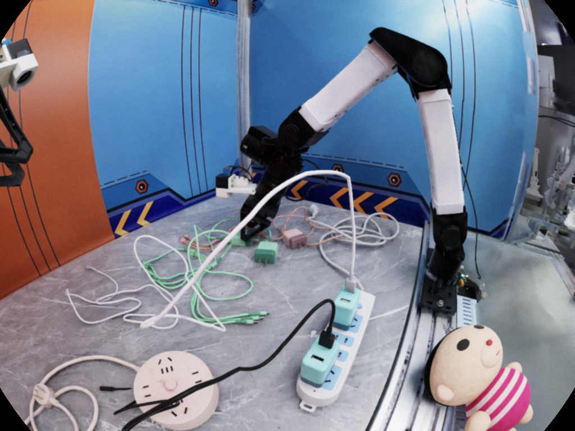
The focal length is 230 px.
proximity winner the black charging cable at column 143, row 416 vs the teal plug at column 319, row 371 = The black charging cable.
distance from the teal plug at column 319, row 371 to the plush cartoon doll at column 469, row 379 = 0.16m.
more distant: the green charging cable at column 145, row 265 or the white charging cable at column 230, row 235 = The green charging cable.
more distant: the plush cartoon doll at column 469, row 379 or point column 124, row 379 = Point column 124, row 379.
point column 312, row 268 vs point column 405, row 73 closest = Point column 405, row 73.
